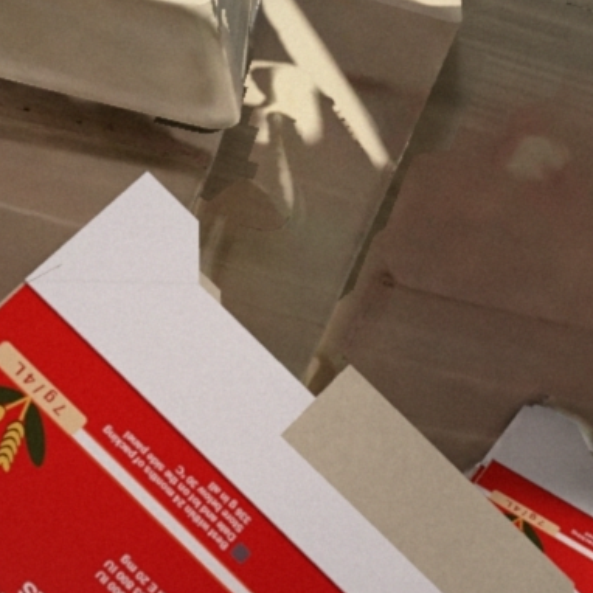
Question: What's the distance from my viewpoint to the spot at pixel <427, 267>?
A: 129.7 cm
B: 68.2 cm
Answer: B

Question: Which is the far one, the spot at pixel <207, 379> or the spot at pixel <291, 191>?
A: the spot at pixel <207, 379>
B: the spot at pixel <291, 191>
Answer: B

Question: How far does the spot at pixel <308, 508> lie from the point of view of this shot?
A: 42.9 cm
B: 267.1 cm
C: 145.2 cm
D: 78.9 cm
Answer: A

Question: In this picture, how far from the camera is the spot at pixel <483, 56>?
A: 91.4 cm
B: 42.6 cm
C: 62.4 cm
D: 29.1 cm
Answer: C

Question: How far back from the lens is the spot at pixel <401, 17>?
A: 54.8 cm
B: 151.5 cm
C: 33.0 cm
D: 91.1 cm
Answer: A

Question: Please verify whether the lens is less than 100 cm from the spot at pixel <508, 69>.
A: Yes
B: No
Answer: A

